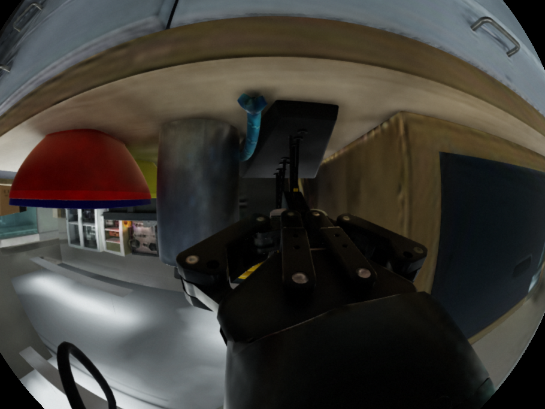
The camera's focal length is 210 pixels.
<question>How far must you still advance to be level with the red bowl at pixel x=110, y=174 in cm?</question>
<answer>2.6 centimeters in the pointing direction.</answer>
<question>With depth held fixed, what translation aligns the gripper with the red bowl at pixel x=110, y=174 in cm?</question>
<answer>Move 18.2 centimeters to the left and 2.0 centimeters up.</answer>
